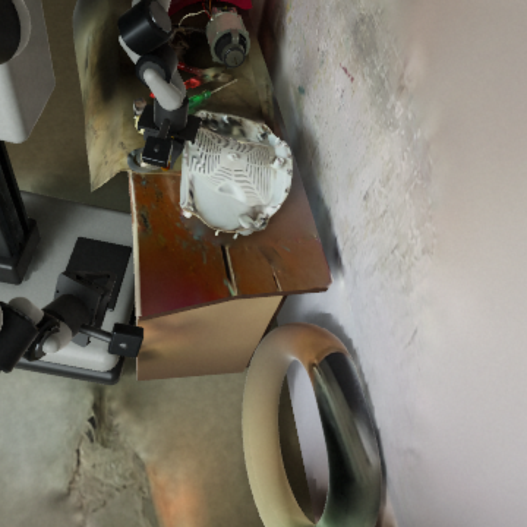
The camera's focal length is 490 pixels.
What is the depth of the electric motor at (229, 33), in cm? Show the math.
Actual size ≈ 10.1 cm
Endpoints: (207, 39), (245, 29)
Apparent size = √((245 − 207)² + (39 − 29)²) = 39 px
Distance = focal length × actual size ÷ apparent size = 490 × 10.1 ÷ 39 = 126.9 cm
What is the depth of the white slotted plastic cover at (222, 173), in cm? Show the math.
Actual size ≈ 22.5 cm
Endpoints: (181, 167), (289, 185)
Apparent size = √((289 − 181)² + (185 − 167)²) = 109 px
Distance = focal length × actual size ÷ apparent size = 490 × 22.5 ÷ 109 = 101.1 cm
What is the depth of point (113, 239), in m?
1.361
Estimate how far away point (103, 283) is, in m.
1.277
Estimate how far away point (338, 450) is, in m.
0.866
